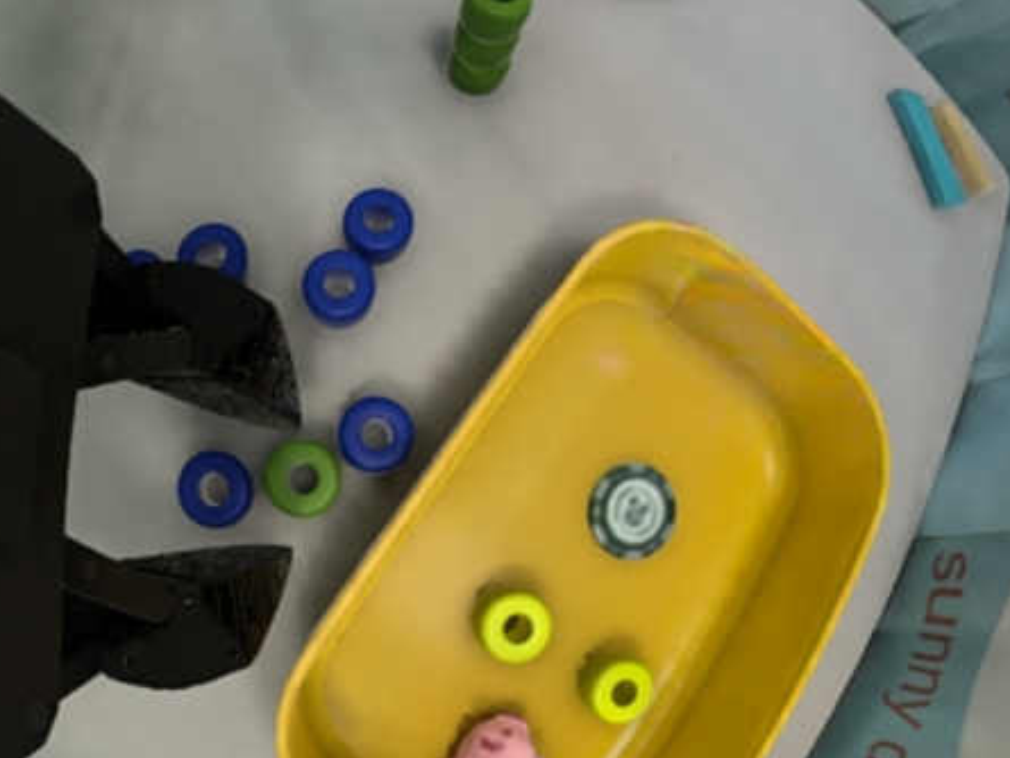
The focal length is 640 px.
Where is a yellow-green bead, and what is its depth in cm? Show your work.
Location: (518, 647)
Edges: (483, 595), (540, 652)
Apparent size = √((540 - 483)² + (652 - 595)²) = 81 px
Real size ≈ 3.0 cm
Depth = focal length · real size / apparent size = 640 · 3.0 / 81 = 23.7 cm
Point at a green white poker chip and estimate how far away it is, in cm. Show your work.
Location: (645, 518)
Edges: (632, 463), (632, 559)
Apparent size = 559 - 463 = 96 px
Real size ≈ 4.0 cm
Depth = focal length · real size / apparent size = 640 · 4.0 / 96 = 26.7 cm
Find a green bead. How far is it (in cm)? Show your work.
Location: (278, 479)
Edges: (274, 450), (331, 507)
Apparent size = √((331 - 274)² + (507 - 450)²) = 81 px
Real size ≈ 2.8 cm
Depth = focal length · real size / apparent size = 640 · 2.8 / 81 = 22.1 cm
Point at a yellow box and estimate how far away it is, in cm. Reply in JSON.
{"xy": [357, 743], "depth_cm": 21.3}
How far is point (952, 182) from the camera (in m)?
0.367
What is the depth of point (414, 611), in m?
0.228
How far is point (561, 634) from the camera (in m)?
0.245
